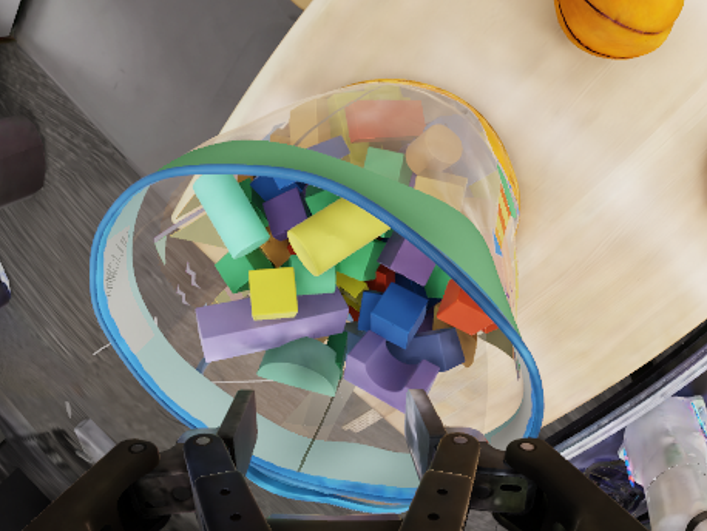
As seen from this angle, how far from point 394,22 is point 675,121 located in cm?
31.6

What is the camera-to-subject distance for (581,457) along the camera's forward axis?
2.192 ft

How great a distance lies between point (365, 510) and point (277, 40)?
58.69 inches

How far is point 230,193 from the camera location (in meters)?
0.340

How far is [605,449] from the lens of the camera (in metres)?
0.646

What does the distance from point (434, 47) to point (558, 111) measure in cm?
14.3

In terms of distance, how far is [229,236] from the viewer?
0.340 m

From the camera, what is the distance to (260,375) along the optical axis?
0.384 m

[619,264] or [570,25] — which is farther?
[619,264]

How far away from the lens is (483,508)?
107 mm

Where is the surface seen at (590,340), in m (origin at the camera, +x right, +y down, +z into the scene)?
(0.297, 0.088, 0.478)

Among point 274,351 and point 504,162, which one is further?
point 504,162

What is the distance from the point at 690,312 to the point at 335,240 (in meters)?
0.453

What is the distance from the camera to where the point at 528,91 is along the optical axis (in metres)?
0.396

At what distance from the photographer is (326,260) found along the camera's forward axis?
0.301 m

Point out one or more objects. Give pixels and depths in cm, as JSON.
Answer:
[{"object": "green half round block", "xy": [318, 361], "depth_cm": 37.3}, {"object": "long purple brick", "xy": [223, 320], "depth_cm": 35.0}, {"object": "round orange toy", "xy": [595, 0], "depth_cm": 24.9}, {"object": "green cylinder", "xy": [233, 221], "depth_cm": 33.7}, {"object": "yellow cube", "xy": [270, 298], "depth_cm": 33.0}, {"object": "purple arch", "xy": [366, 355], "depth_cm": 35.9}]

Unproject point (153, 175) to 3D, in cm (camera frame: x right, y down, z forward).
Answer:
(-10.5, -4.9, 20.9)

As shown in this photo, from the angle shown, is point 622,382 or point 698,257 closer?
point 698,257
